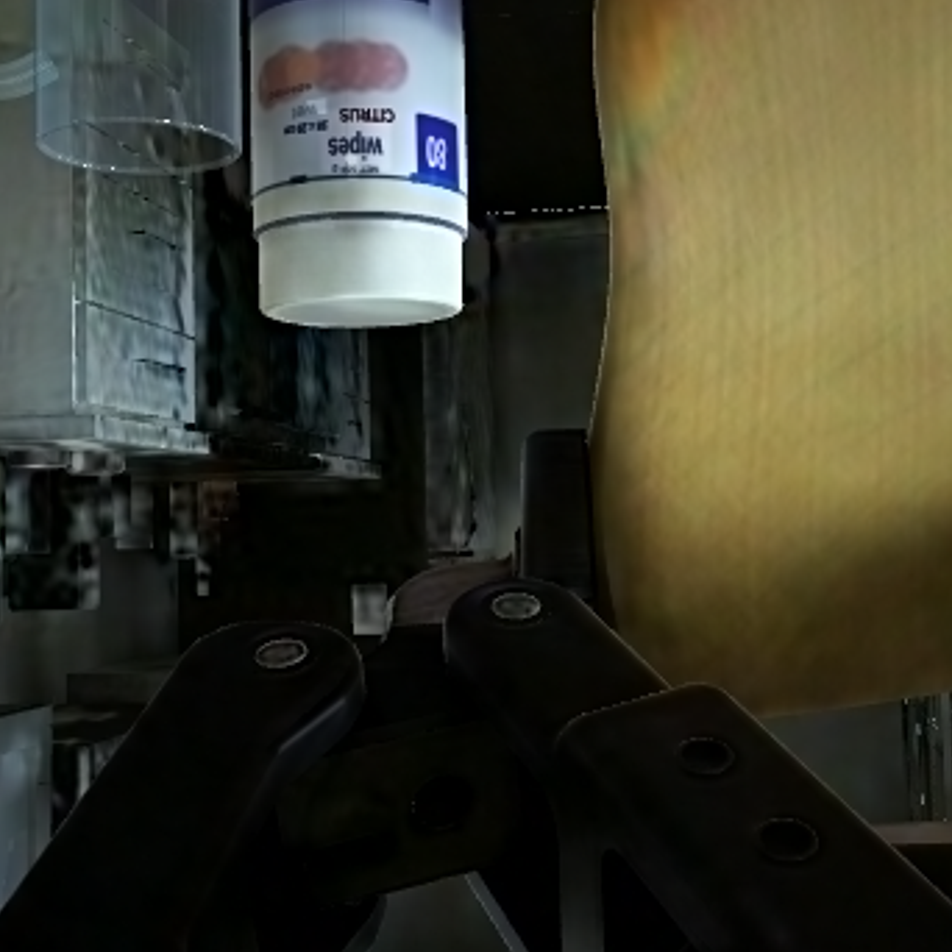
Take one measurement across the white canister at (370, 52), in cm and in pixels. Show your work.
Real size ≈ 10.6 cm
Opposite edges: (250, 55), (464, 51)
Size in the image = sqrt((464 - 250)^2 + (55 - 51)^2) = 214 px
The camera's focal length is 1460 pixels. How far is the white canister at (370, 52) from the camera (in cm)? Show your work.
Depth = focal length * real size / size in the image = 1460 * 10.6 / 214 = 72.3 cm
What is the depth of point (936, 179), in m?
0.15
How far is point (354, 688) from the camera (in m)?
0.11
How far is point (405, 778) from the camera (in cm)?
11.4
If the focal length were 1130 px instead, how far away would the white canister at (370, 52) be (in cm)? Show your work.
Depth = focal length * real size / size in the image = 1130 * 10.6 / 214 = 56.0 cm
